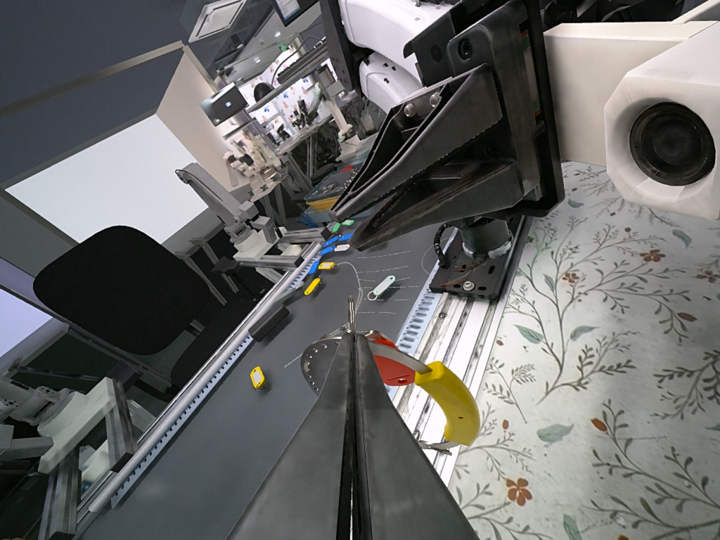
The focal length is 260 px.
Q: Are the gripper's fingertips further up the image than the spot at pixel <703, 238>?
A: No.
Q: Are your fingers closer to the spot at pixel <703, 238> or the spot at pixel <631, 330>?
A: The spot at pixel <631, 330> is nearest.
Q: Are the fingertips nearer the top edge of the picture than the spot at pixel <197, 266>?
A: No.
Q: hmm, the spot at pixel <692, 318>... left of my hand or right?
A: Right, that's it.
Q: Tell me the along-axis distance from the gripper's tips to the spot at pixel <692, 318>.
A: The spot at pixel <692, 318>: 10 cm.
